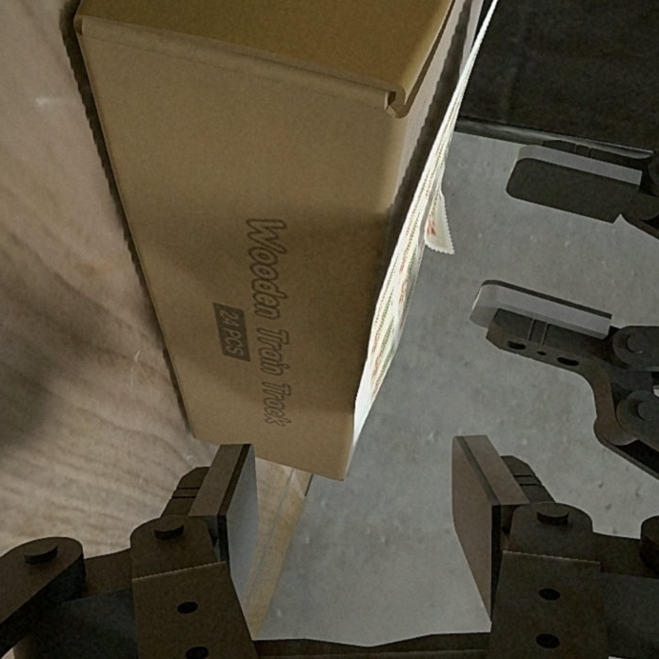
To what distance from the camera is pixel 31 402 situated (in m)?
0.172

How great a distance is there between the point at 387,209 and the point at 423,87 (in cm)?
2.6

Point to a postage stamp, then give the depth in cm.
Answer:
(433,240), 23.1 cm

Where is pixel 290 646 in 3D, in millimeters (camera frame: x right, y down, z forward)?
(-5, 39, 88)

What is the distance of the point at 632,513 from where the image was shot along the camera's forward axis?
92.1cm

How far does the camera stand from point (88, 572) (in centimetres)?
11.2

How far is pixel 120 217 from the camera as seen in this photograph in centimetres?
19.0

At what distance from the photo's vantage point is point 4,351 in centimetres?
15.5

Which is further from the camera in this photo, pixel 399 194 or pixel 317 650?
pixel 399 194

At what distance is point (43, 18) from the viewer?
0.444ft

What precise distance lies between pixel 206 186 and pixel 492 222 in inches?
36.91

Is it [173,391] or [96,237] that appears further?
[173,391]

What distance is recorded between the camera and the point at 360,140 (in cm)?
14.1

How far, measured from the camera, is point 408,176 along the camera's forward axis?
16.8 cm

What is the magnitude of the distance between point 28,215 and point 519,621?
0.399 ft

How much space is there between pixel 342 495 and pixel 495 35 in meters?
0.596

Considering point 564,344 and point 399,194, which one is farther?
point 564,344

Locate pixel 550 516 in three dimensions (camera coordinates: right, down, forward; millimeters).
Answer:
(34, 29, 111)
